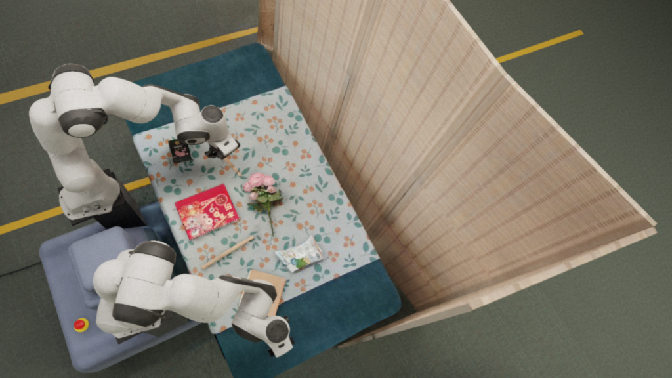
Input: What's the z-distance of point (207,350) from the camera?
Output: 2.41 m
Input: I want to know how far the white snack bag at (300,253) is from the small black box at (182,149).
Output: 0.66 m
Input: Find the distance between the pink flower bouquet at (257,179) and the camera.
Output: 1.91 m
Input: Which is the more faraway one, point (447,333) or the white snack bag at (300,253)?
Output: point (447,333)
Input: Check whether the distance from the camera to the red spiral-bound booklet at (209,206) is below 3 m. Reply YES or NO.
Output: YES
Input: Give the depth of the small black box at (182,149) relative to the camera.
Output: 1.94 m
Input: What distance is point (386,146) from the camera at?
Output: 1.89 m
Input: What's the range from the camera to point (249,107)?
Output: 2.11 m
